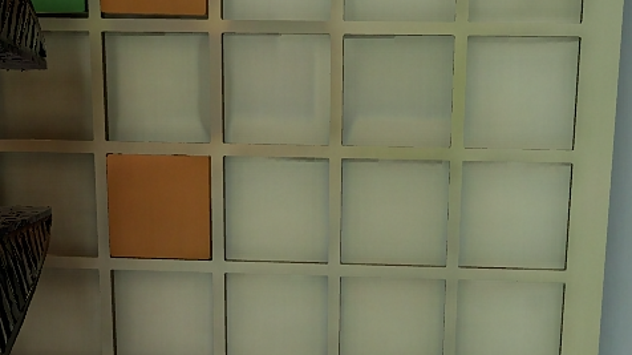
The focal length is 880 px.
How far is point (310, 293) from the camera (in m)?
0.22
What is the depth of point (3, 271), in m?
0.16
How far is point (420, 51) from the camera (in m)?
0.21
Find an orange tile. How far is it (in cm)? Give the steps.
Location: (163, 208)
Edge pixels: (108, 206), (211, 206)
Size in the image = 211 - 108 = 103 px
Physical size ≈ 2.6 cm
Depth = focal length * physical size / size in the image = 880 * 2.6 / 103 = 22.2 cm
